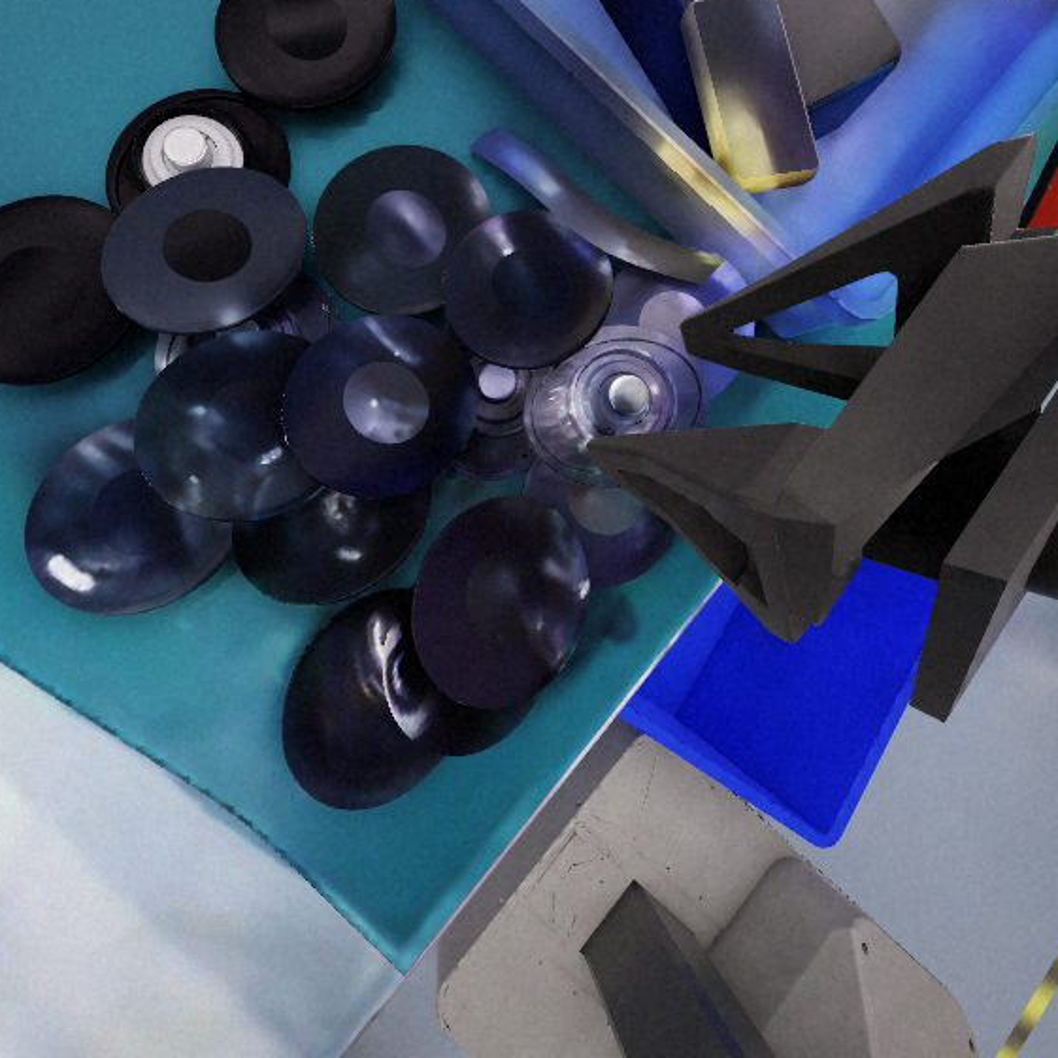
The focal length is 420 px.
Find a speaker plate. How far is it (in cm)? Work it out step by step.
Location: (610, 529)
Opposite edges: (524, 475), (647, 569)
Apparent size = √((647 − 524)² + (569 − 475)²) = 155 px
Actual size ≈ 6.4 cm
Depth = focal length × actual size ÷ apparent size = 420 × 6.4 ÷ 155 = 17.3 cm
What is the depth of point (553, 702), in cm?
18.6
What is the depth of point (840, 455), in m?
0.074
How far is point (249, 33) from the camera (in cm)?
17.7
